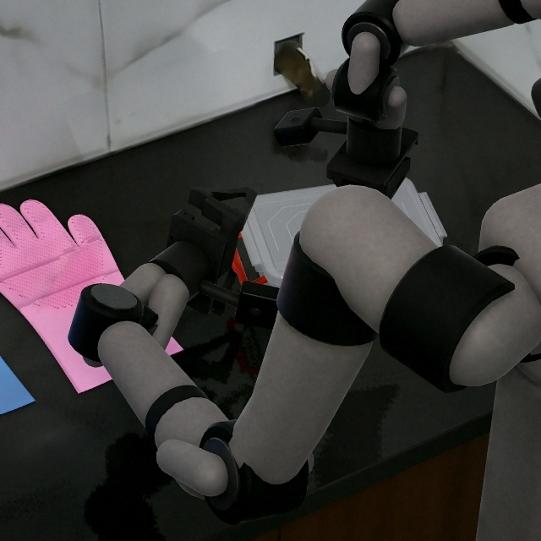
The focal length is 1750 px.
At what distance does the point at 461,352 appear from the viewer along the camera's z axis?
4.156ft

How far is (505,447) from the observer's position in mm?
1454

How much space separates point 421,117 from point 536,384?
89.3 centimetres

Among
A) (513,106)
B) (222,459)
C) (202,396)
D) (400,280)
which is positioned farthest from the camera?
(513,106)

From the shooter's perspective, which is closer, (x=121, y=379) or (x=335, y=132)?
(x=121, y=379)

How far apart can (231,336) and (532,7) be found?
518 mm

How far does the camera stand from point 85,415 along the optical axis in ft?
6.005

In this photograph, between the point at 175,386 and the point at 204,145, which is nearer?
the point at 175,386

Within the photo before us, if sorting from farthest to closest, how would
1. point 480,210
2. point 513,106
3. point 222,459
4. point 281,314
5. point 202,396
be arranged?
point 513,106
point 480,210
point 202,396
point 222,459
point 281,314

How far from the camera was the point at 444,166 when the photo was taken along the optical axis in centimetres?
215.2

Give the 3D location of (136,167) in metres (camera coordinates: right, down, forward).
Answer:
(-0.164, -0.126, 2.145)

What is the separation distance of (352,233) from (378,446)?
53.4 centimetres

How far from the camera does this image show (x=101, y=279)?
198.0 cm

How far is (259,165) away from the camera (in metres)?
2.150

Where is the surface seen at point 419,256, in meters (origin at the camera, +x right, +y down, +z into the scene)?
(0.111, -0.010, 1.302)

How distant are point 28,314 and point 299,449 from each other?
58.8cm

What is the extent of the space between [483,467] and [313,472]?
24.2cm

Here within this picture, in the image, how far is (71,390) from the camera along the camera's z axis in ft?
6.096

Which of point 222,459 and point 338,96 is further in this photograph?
point 338,96

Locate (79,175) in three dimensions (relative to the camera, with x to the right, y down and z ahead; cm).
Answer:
(-23.2, -11.6, 213.2)

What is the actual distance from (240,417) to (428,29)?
1.504ft

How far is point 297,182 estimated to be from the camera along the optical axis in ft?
6.975

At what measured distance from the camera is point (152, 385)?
160.9cm
